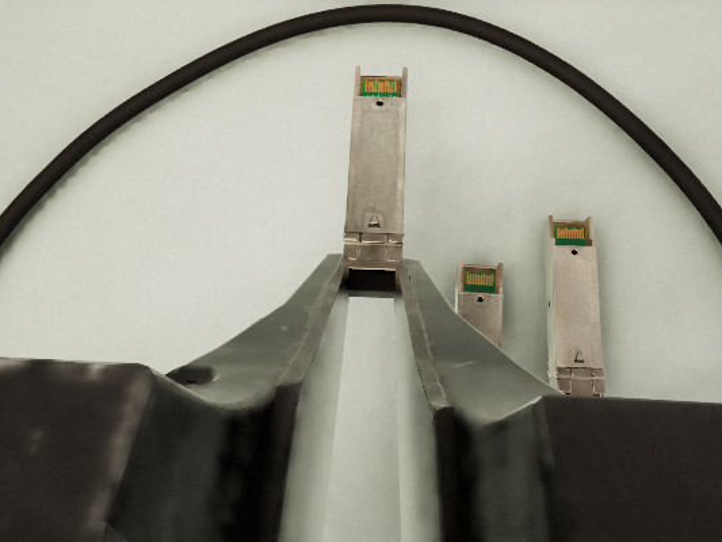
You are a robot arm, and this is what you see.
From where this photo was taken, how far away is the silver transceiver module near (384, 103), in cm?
Approximately 15.8 cm.
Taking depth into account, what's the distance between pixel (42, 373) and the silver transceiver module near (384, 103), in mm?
Approximately 133 mm.
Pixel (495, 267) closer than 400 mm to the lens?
Yes.
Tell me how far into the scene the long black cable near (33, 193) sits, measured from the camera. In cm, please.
Approximately 21.0 cm.
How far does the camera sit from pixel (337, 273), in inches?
Approximately 5.1 in.
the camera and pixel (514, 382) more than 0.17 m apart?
No.
